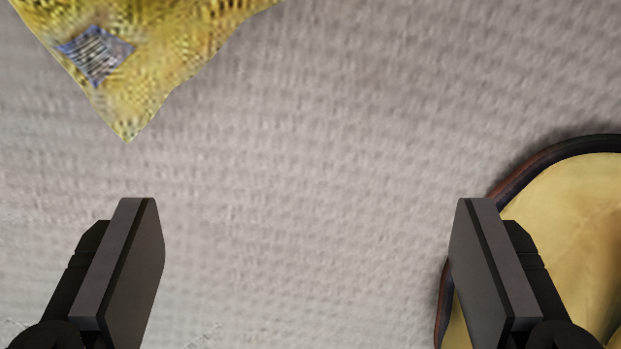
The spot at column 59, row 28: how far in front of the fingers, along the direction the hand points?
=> Estimated 7.0 cm.
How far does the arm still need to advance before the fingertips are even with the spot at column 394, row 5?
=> About 10.9 cm along the axis.
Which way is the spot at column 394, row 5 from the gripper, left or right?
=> That's right.
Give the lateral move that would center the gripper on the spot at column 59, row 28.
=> Estimate: 8.0 cm to the left.
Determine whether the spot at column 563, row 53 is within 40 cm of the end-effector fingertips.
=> yes
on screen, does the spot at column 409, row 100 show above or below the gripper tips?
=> In the shot, the spot at column 409, row 100 is above the gripper tips.
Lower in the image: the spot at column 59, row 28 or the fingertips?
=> In the image, the fingertips appear lower than the spot at column 59, row 28.
